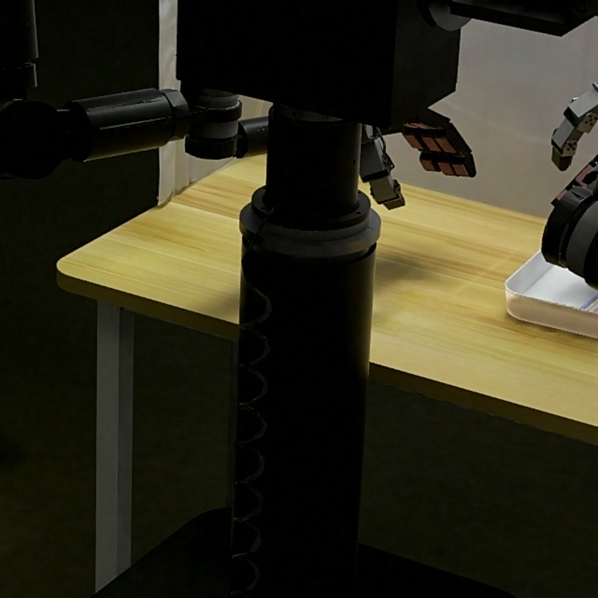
### The surface at x=586, y=19 further away than the surface at x=589, y=530? True or false?
False.

### The surface at x=382, y=74 further away than the surface at x=512, y=541? True or false?
False.

### The surface at x=103, y=156 further away than the surface at x=445, y=263? True or false?
False.

### How far does the camera sit from the surface at x=239, y=336? Round it.
2.9 meters.

### Between the surface at x=589, y=530 and the surface at x=103, y=156, what's the distance? Round it.
1.6 meters.

### What is the true 3D distance from the surface at x=586, y=19 to the surface at x=445, y=263? Round it.
0.8 meters.

